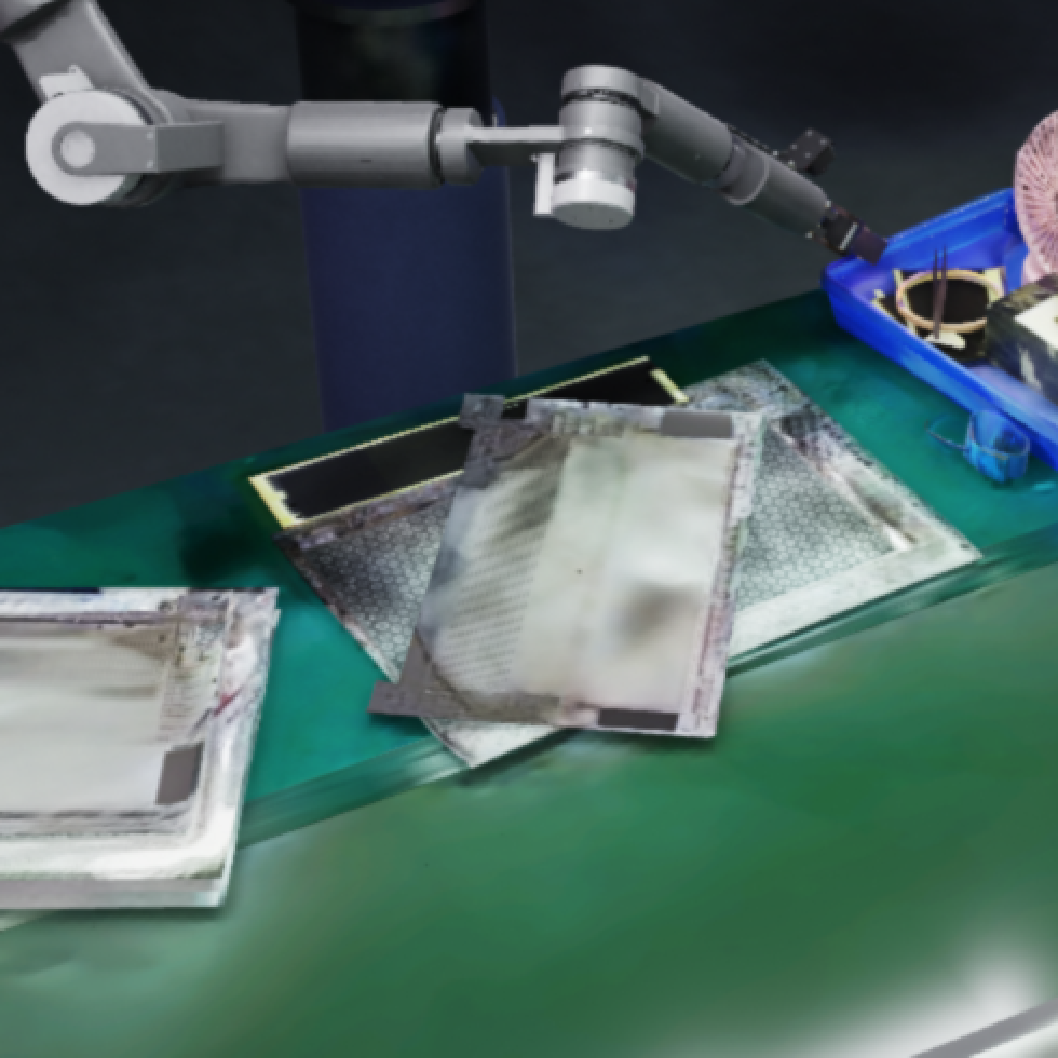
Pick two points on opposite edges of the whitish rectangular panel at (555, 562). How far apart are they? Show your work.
Actual size ~ 21.2 cm
Edge pixels: (438, 554), (740, 576)
Apparent size = sqrt((740 - 438)**2 + (576 - 554)**2) = 303 px
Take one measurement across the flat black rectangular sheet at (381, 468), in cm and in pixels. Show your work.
Actual size ~ 15.8 cm
Edge pixels: (266, 503), (470, 442)
Apparent size = sqrt((470 - 266)**2 + (503 - 442)**2) = 213 px
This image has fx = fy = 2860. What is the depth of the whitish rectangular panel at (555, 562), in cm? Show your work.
Distance from the camera = focal length * actual size / apparent size = 2860 * 21.2 / 303 = 200.1 cm
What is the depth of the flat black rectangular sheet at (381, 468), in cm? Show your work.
Distance from the camera = focal length * actual size / apparent size = 2860 * 15.8 / 213 = 212.2 cm
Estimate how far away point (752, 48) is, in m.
4.174
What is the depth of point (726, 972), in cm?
169.7
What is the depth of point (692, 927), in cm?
172.6
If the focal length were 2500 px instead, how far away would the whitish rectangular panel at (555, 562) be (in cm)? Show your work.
Distance from the camera = focal length * actual size / apparent size = 2500 * 21.2 / 303 = 174.9 cm
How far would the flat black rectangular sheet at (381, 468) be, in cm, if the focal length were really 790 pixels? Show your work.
Distance from the camera = focal length * actual size / apparent size = 790 * 15.8 / 213 = 58.6 cm
